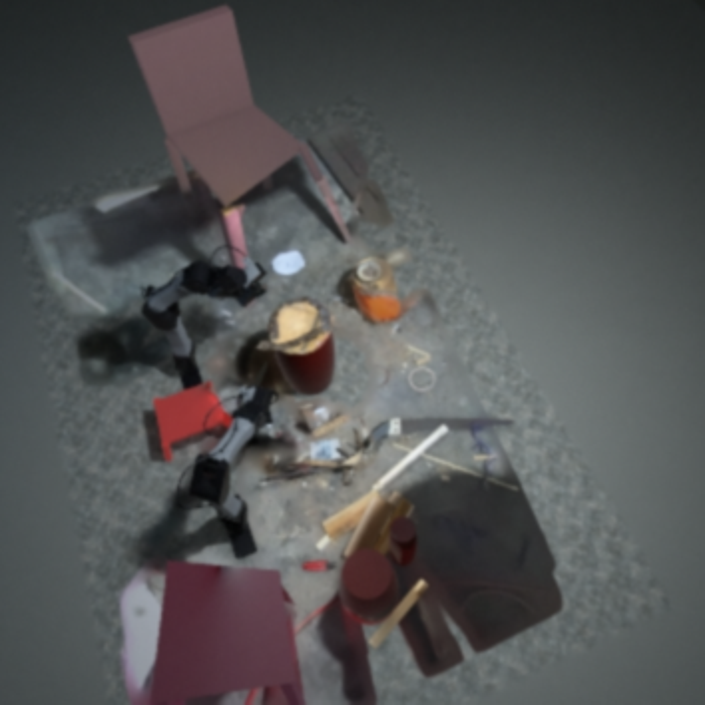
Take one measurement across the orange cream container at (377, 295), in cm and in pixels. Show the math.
Physical size ≈ 24.4 cm
Endpoints: (365, 258), (386, 322)
Size in the image = √((386 − 365)² + (322 − 258)²) = 67 px
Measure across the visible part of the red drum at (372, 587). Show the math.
Physical size ≈ 15.9 cm
Endpoints: (339, 587), (398, 587)
Size in the image = 398 − 339 = 59 px
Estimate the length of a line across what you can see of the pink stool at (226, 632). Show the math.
Physical size ≈ 37.9 cm
Endpoints: (159, 632), (294, 632)
Size in the image = 294 − 159 = 135 px
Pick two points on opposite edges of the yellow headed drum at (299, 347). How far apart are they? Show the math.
Physical size ≈ 19.1 cm
Endpoints: (276, 356), (332, 337)
Size in the image = √((332 − 276)² + (356 − 337)²) = 59 px
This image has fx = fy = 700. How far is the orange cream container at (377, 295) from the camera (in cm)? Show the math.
Distance from the camera = focal length × physical size / size in the image = 700 × 24.4 / 67 = 254.9 cm
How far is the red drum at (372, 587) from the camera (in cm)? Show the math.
Distance from the camera = focal length × physical size / size in the image = 700 × 15.9 / 59 = 188.6 cm
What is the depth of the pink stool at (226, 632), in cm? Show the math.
Distance from the camera = focal length × physical size / size in the image = 700 × 37.9 / 135 = 196.5 cm
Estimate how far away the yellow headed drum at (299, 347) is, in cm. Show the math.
Distance from the camera = focal length × physical size / size in the image = 700 × 19.1 / 59 = 226.6 cm
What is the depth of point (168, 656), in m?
1.770
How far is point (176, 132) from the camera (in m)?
2.519
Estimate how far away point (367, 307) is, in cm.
250.6
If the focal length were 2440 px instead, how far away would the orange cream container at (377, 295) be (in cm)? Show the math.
Distance from the camera = focal length × physical size / size in the image = 2440 × 24.4 / 67 = 888.6 cm
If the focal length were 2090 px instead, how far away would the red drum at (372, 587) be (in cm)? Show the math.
Distance from the camera = focal length × physical size / size in the image = 2090 × 15.9 / 59 = 563.2 cm
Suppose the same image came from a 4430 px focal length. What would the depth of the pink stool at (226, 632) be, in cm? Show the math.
Distance from the camera = focal length × physical size / size in the image = 4430 × 37.9 / 135 = 1243.7 cm
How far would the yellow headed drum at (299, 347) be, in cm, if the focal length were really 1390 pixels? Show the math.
Distance from the camera = focal length × physical size / size in the image = 1390 × 19.1 / 59 = 450.0 cm
